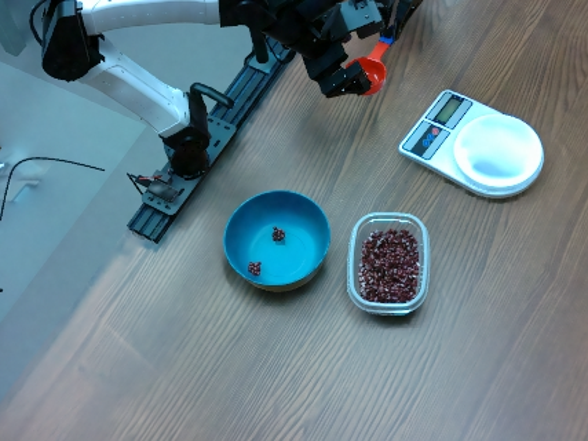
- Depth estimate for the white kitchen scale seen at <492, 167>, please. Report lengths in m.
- 1.40 m.
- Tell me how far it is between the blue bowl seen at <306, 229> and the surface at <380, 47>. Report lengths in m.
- 0.32 m.
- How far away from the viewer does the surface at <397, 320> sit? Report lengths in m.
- 1.33 m.
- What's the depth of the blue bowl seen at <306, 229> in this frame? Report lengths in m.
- 1.42 m.
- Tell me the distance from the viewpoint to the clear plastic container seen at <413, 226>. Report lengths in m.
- 1.34 m.
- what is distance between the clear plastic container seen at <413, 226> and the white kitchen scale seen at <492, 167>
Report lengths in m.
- 0.18 m.
